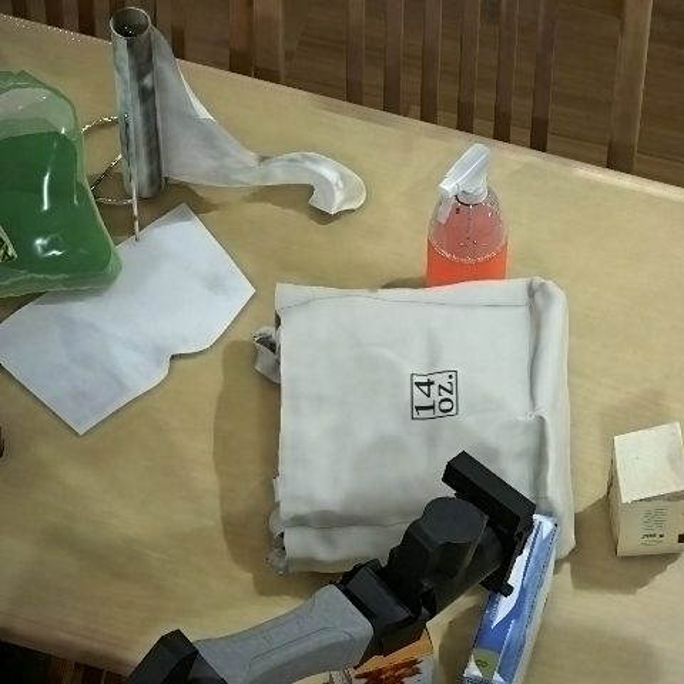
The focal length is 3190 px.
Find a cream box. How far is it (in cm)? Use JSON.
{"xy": [639, 527], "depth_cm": 325.8}
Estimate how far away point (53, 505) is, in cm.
332.3
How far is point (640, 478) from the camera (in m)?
3.223
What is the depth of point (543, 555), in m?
3.153
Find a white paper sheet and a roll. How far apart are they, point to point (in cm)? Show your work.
White paper sheet: at (181, 278), depth: about 348.4 cm
Roll: at (157, 93), depth: about 341.2 cm
Offset in the image plane: about 19.8 cm
Depth offset = 348.4 - 341.2 = 7.2 cm
Straight-line distance = sqrt(offset in the image plane^2 + depth offset^2) = sqrt(19.8^2 + 7.2^2) = 21.1 cm
